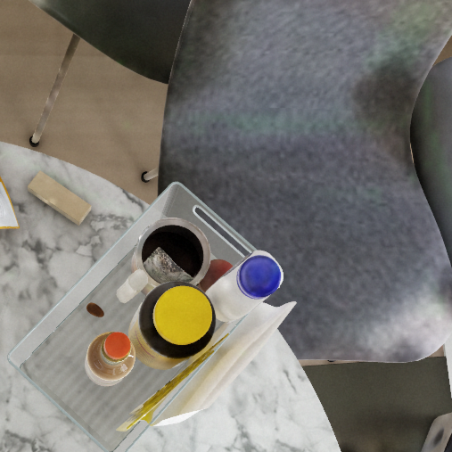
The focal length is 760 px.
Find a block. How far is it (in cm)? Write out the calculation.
Pixel: (73, 201)
Edges: (33, 179), (86, 216)
Size in the image = √((86 - 33)² + (216 - 179)²) = 65 px
Real size ≈ 7.5 cm
Depth = focal length × real size / size in the image = 760 × 7.5 / 65 = 87.7 cm
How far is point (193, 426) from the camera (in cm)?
84.4
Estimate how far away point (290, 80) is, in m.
1.22
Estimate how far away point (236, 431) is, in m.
0.85
